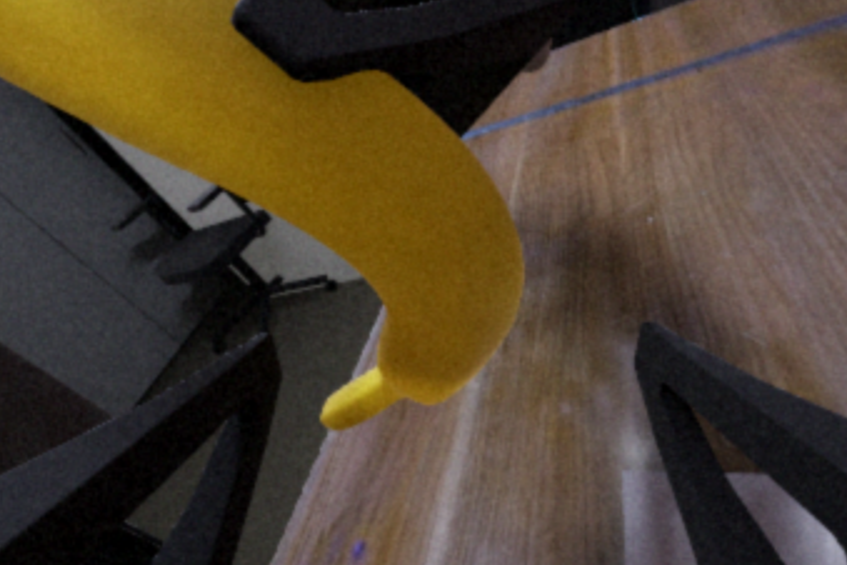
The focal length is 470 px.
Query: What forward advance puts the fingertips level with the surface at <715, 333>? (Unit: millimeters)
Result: approximately 118 mm
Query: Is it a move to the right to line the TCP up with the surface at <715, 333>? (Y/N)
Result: Y
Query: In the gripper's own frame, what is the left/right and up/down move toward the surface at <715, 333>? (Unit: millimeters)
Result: right 150 mm; down 102 mm
